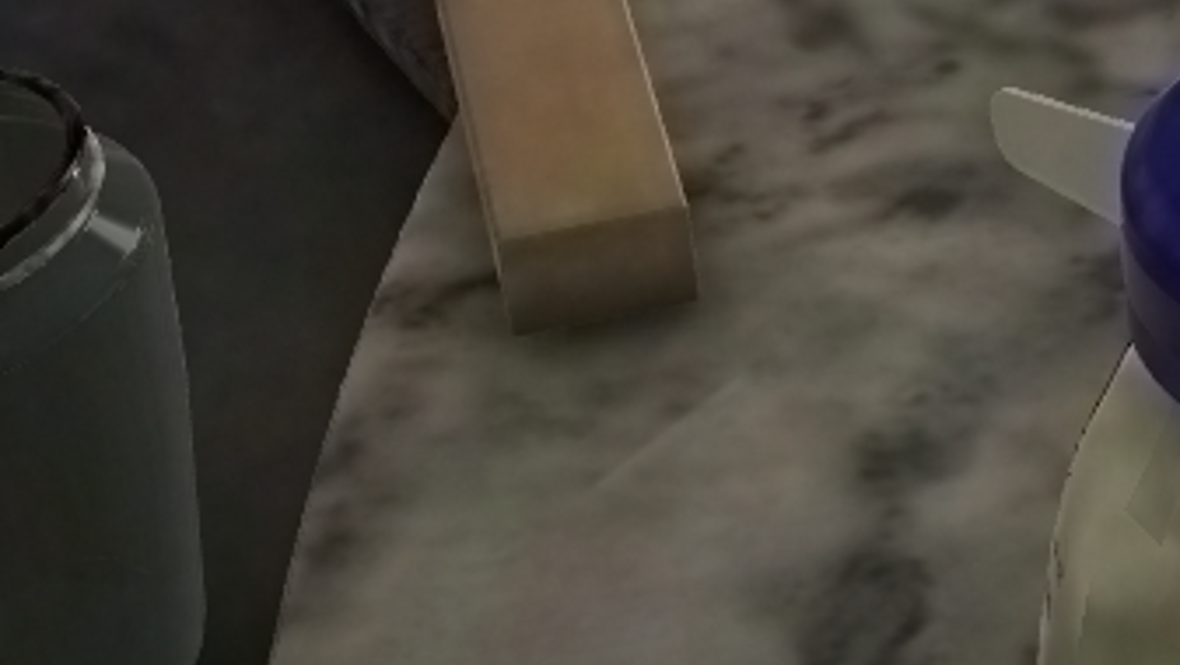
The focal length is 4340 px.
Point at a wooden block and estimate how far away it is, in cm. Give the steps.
Position in the image: (505, 22)
Endpoints: (466, 138), (654, 95)
Span in pixels = √((654 - 466)² + (138 - 95)²) = 193 px
Physical span ≈ 2.5 cm
Depth = focal length × physical span / span in pixels = 4340 × 2.5 / 193 = 56.2 cm
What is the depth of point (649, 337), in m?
0.55
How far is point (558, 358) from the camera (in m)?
0.55
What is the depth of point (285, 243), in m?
1.06
